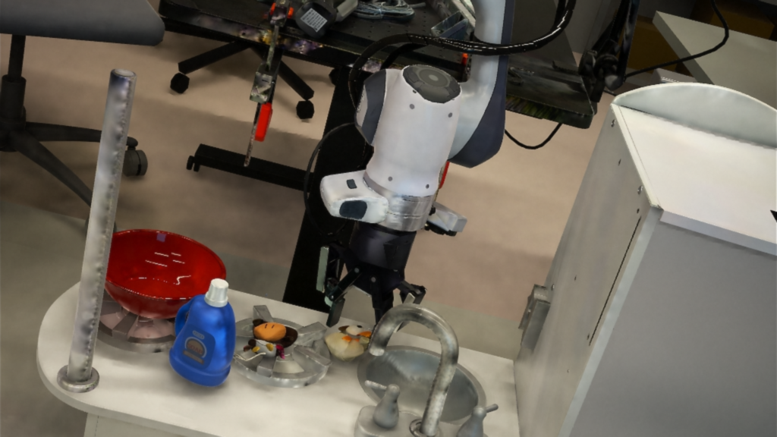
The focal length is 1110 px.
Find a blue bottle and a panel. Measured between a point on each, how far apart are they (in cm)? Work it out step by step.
Blue bottle: at (209, 332), depth ≈ 121.8 cm
Panel: at (759, 117), depth ≈ 130.8 cm
Difference across the image ≈ 68.0 cm
Depth difference = 130.8 − 121.8 = 9.0 cm
Straight-line distance = √(difference across the image² + depth difference²) = √(68.0² + 9.0²) = 68.6 cm
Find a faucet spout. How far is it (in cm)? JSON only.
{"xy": [441, 375], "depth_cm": 121.2}
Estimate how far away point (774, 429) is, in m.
1.143
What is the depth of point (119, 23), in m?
2.176
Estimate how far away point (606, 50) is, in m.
1.571
